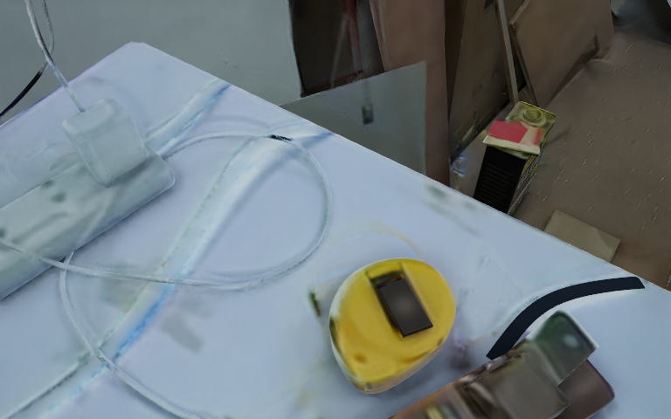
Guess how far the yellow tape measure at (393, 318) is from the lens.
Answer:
approx. 25.6 cm
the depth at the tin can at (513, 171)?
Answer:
approx. 109.1 cm
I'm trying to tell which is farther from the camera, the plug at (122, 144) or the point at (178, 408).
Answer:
the plug at (122, 144)
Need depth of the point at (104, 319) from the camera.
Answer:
approx. 30.0 cm
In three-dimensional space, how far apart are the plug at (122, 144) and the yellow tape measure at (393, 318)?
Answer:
approx. 19.2 cm
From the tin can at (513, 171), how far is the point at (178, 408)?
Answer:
approx. 94.9 cm
